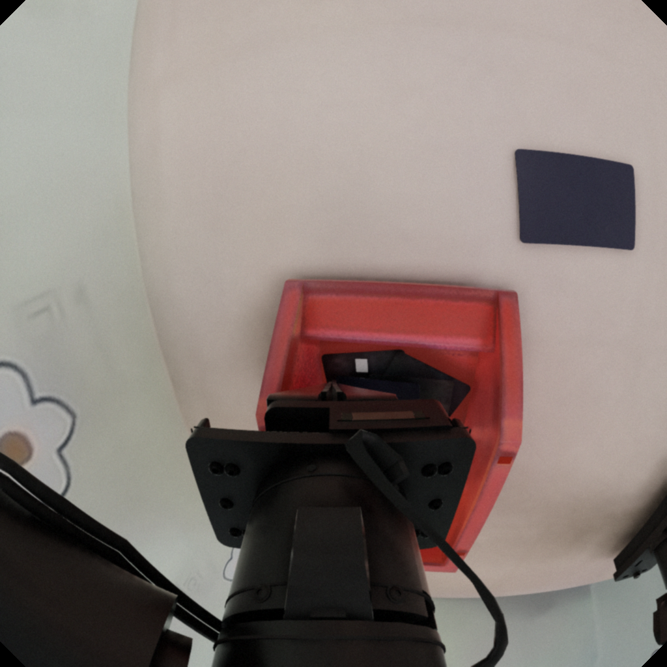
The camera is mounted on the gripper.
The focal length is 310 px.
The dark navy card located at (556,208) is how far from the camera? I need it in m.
0.135
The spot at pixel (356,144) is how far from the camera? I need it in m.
0.154
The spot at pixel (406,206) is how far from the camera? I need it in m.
0.161
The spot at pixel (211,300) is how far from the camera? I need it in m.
0.218
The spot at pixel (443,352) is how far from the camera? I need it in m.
0.185
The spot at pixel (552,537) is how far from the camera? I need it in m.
0.229
